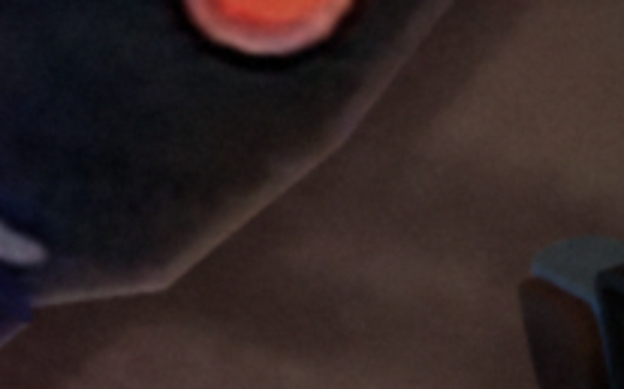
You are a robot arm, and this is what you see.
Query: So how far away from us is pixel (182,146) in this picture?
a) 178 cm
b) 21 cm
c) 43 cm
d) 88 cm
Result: b) 21 cm
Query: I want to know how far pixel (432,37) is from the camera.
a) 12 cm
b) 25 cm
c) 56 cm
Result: b) 25 cm
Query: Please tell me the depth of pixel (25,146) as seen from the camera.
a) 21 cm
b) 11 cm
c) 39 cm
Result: a) 21 cm
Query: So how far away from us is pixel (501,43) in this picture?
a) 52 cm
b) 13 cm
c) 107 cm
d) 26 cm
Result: d) 26 cm
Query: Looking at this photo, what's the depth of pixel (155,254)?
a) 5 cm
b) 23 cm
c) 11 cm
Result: b) 23 cm
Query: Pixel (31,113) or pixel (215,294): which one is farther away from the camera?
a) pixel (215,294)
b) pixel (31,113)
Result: a) pixel (215,294)
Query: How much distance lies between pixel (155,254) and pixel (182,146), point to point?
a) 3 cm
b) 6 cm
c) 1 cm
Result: a) 3 cm
